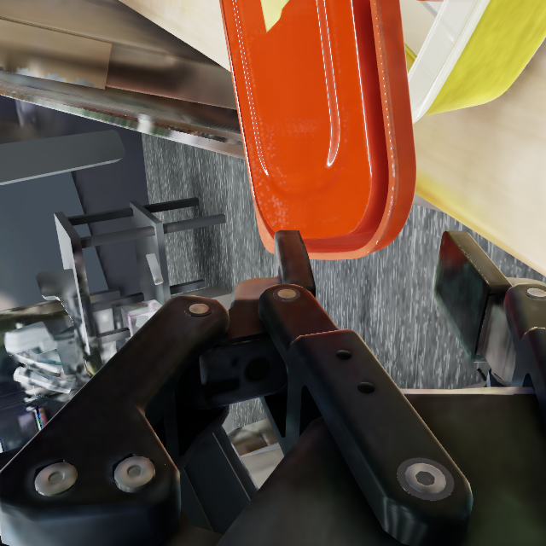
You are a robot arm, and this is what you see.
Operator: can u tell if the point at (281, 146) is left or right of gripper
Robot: left
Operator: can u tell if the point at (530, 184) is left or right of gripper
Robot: right
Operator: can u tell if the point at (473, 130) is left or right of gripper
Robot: right
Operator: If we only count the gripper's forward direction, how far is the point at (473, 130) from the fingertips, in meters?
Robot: 0.110 meters
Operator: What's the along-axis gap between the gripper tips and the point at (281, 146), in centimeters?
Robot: 9.5 centimeters
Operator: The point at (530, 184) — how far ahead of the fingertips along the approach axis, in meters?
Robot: 0.077 meters
